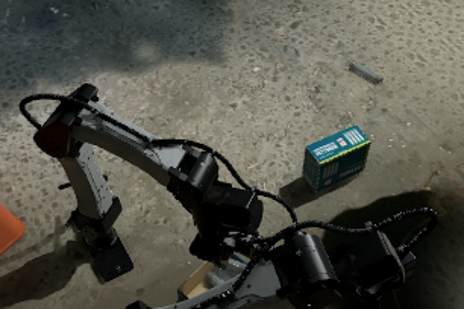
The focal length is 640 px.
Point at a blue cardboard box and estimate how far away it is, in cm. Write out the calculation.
Position in the image: (349, 161)
Endpoints: (301, 173), (371, 141)
Span in pixels = √((371 - 301)² + (173 - 141)²) = 77 px
True span ≈ 17.9 cm
Distance from the camera = focal length × true span / span in pixels = 640 × 17.9 / 77 = 148.8 cm
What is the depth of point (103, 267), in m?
1.36
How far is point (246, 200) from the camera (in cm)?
106.5
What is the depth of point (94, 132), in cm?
104.0
